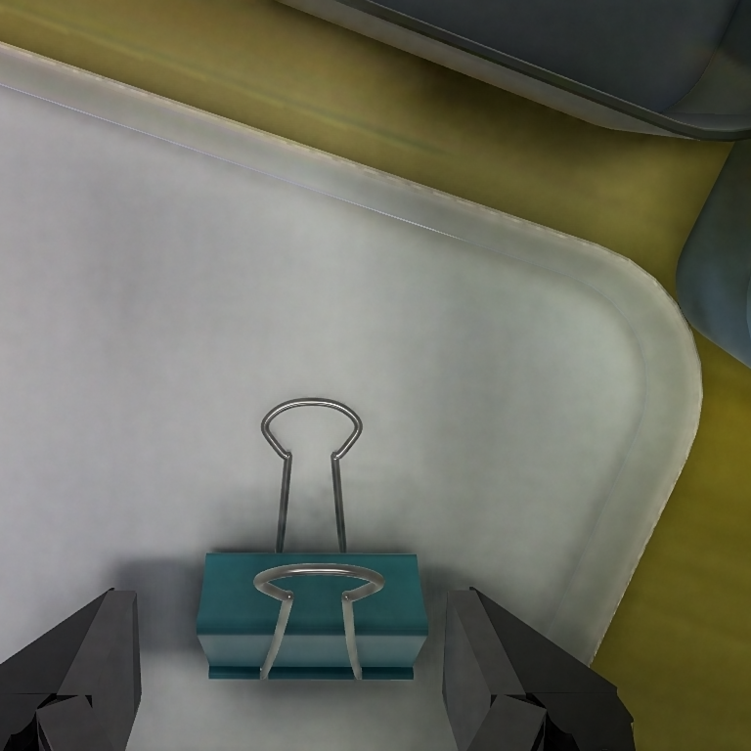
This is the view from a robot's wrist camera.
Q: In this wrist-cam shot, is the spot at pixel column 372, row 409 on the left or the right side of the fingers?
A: Right
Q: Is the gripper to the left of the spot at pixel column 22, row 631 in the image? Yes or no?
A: No
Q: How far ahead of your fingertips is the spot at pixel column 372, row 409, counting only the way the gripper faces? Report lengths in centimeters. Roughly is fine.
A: Approximately 1 cm
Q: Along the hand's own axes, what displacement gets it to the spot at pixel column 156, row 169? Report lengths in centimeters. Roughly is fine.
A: 3 cm to the left / 10 cm up / 1 cm forward
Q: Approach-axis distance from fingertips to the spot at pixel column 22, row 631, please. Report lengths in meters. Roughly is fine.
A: Approximately 0.01 m
